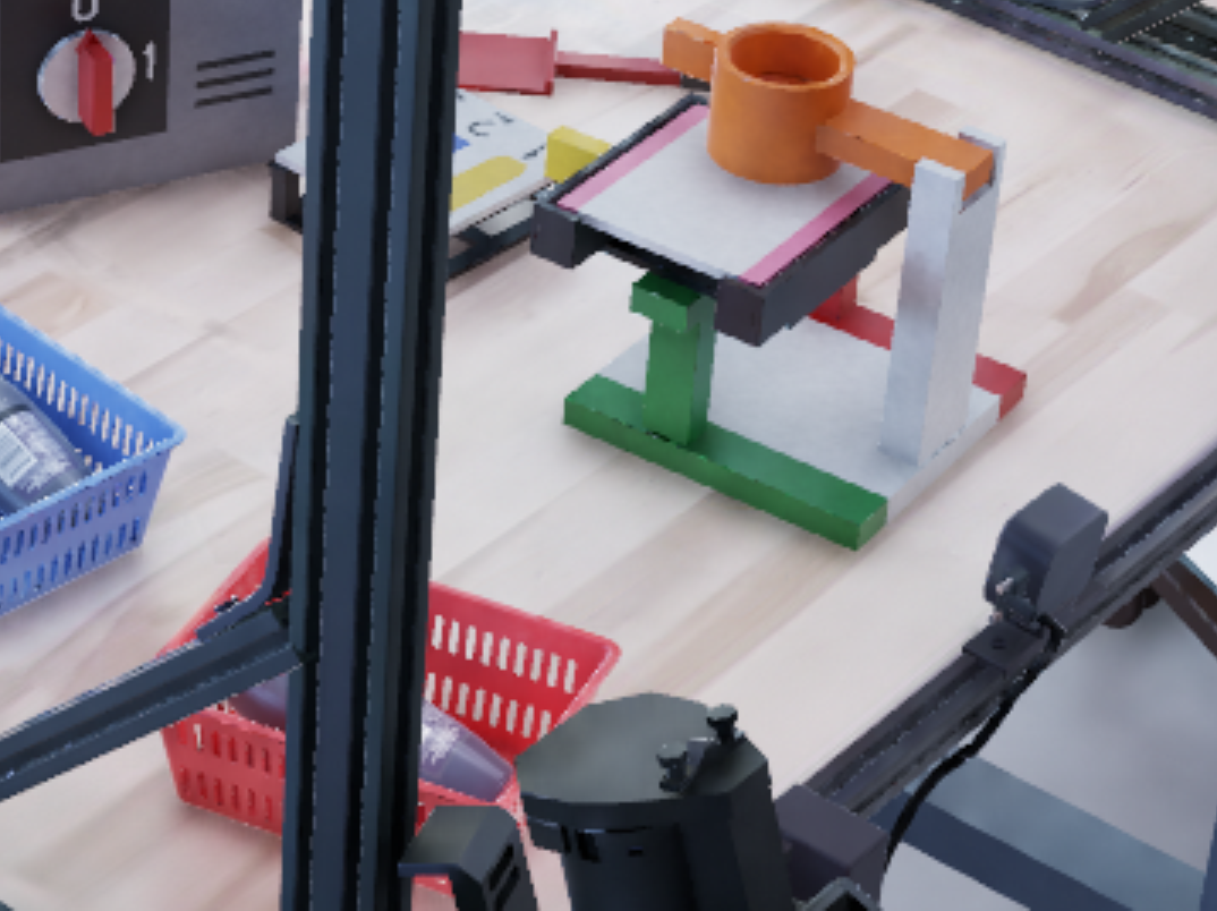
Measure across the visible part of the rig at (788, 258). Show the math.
Physical size ≈ 17.7 cm
Edge pixels: (692, 478), (857, 102)
Size in the image = √((857 − 692)² + (478 − 102)²) = 411 px
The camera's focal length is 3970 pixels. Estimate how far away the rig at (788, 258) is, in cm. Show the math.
Distance from the camera = focal length × physical size / size in the image = 3970 × 17.7 / 411 = 171.0 cm
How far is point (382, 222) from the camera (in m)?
1.145
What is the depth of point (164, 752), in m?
1.527
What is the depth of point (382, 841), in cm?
124.4
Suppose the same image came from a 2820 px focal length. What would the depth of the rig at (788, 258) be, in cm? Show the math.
Distance from the camera = focal length × physical size / size in the image = 2820 × 17.7 / 411 = 121.4 cm
